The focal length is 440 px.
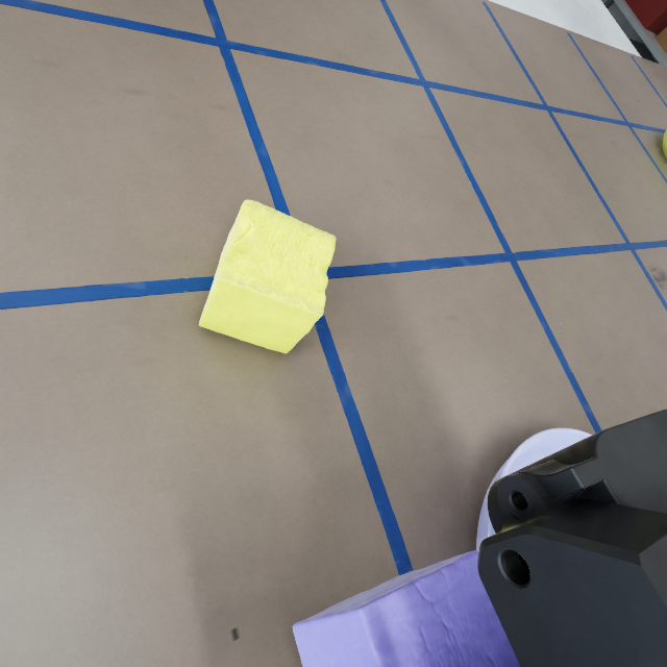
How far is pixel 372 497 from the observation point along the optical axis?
0.278 meters

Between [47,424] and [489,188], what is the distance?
18.16 inches

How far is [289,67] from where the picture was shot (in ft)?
1.382

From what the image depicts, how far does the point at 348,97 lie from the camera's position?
442 millimetres

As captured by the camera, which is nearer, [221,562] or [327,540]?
[221,562]

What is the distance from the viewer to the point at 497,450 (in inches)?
13.28

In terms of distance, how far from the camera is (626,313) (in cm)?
50.3

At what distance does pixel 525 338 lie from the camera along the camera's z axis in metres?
0.407

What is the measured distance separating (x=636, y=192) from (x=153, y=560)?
768 mm

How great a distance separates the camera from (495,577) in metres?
0.078

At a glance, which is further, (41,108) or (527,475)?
(41,108)

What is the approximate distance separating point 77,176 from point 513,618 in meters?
0.320

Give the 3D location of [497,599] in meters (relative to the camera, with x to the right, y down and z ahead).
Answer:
(0.029, 0.047, 0.078)

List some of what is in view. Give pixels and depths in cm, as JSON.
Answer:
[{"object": "yellow block", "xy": [276, 307], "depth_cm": 24.4}]

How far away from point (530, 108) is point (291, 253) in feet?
1.788

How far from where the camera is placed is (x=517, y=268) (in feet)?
1.465

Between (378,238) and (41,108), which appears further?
(378,238)

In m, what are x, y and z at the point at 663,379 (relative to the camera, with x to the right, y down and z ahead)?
(0.359, 0.050, 0.478)
